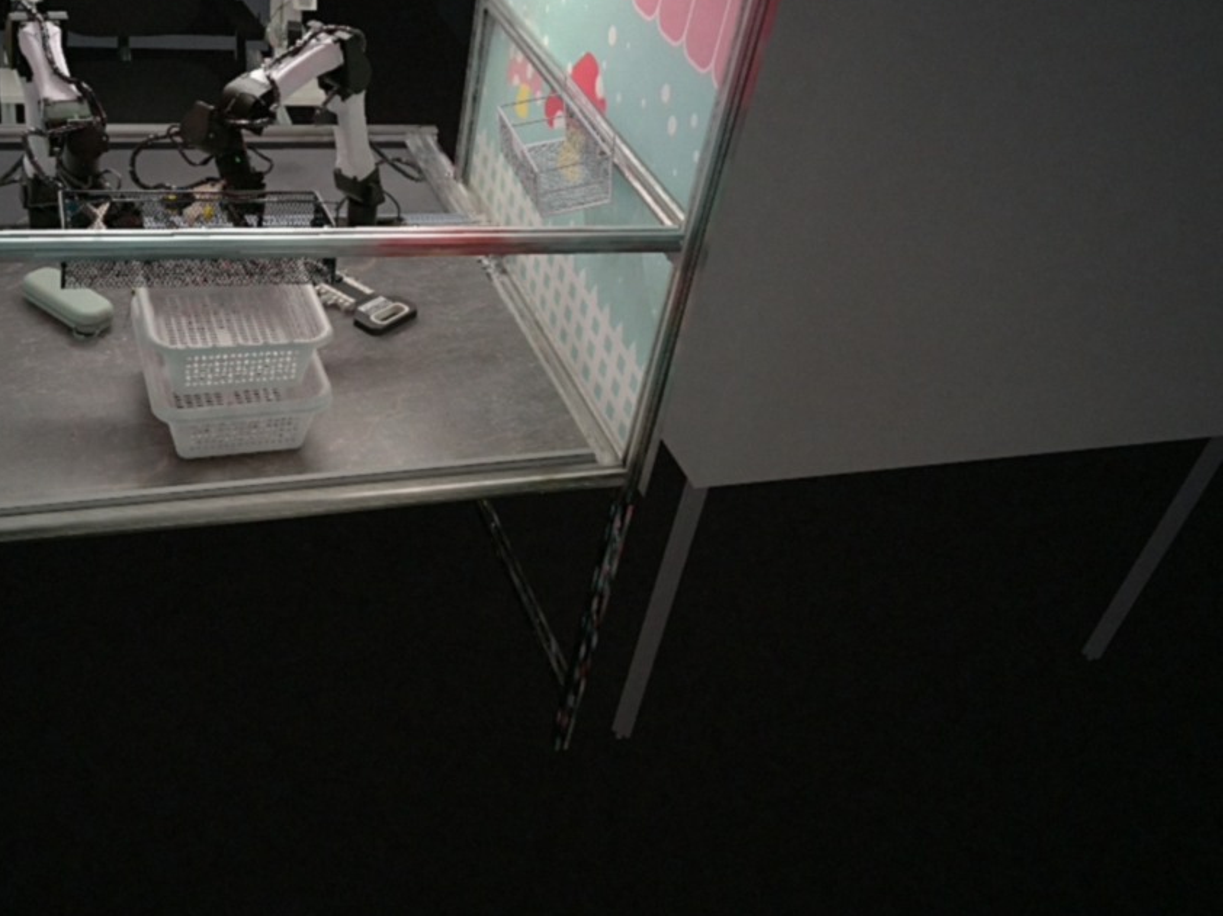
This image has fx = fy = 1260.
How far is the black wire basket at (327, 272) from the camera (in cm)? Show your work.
True span ≈ 36.9 cm
Edges: (61, 275), (335, 270)
Apparent span = √((335 - 61)² + (275 - 270)²) = 274 px
Depth = focal length · true span / apparent span = 1260 · 36.9 / 274 = 169.7 cm
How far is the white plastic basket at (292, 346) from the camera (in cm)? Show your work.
True span ≈ 26.6 cm
Edges: (147, 338), (332, 336)
Apparent span = √((332 - 147)² + (338 - 336)²) = 185 px
Depth = focal length · true span / apparent span = 1260 · 26.6 / 185 = 181.2 cm
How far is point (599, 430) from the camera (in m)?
2.222
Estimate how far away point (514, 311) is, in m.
2.499
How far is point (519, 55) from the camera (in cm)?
253.8
